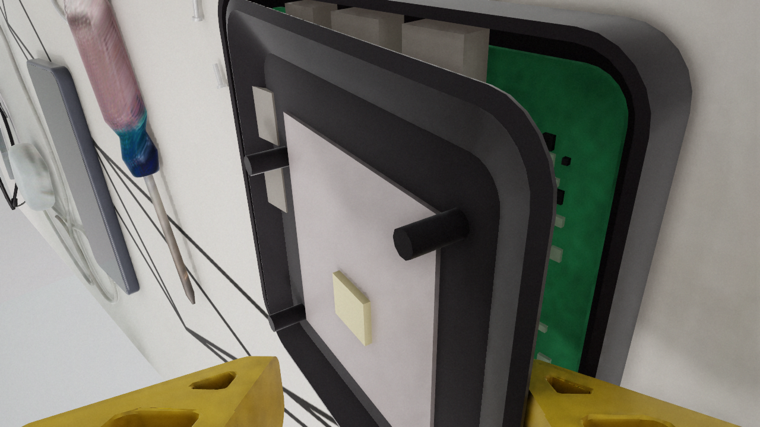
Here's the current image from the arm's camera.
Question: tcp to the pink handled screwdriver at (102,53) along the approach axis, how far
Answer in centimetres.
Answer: Something like 16.8 centimetres.

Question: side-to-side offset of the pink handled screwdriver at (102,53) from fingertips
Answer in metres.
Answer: Maybe 0.126 metres to the left.

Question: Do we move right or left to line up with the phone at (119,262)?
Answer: Easy: left.

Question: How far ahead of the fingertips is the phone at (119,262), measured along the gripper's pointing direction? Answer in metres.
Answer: About 0.241 metres, forward only.

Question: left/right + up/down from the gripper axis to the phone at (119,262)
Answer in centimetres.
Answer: Shift 18.7 centimetres to the left and 13.8 centimetres down.

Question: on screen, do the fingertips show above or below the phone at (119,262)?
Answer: The fingertips appear below the phone at (119,262) in the picture.

